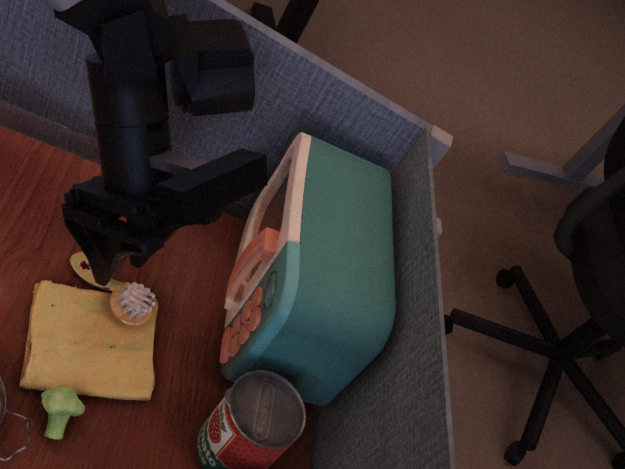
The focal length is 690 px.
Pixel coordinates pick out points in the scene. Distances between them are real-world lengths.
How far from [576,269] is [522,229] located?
85.3 cm

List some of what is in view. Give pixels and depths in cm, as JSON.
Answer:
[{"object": "yellow brush", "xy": [139, 310], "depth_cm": 60.0}, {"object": "tomato sauce can", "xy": [220, 456], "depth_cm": 54.8}, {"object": "teal toy microwave", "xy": [311, 259], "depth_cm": 56.2}, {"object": "green toy broccoli", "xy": [58, 408], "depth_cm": 51.6}]

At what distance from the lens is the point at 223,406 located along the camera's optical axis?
53.9cm

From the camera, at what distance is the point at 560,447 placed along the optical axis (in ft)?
5.930

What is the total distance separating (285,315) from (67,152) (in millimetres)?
336

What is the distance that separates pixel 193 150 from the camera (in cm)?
78.3

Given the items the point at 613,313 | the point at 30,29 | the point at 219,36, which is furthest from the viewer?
the point at 613,313

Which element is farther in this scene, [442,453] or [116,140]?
[116,140]

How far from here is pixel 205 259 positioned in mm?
715

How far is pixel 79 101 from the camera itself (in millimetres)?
783

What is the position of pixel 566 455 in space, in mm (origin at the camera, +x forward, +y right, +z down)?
(1797, 652, 569)

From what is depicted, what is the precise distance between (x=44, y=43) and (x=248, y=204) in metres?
0.286

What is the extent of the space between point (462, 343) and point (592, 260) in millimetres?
486

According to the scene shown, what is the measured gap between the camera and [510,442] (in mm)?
1739

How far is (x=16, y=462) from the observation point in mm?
510

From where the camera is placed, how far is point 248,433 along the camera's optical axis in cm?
52.8

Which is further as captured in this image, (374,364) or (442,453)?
(374,364)

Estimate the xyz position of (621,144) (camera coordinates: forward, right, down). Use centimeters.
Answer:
(157.5, 69.9, -20.4)
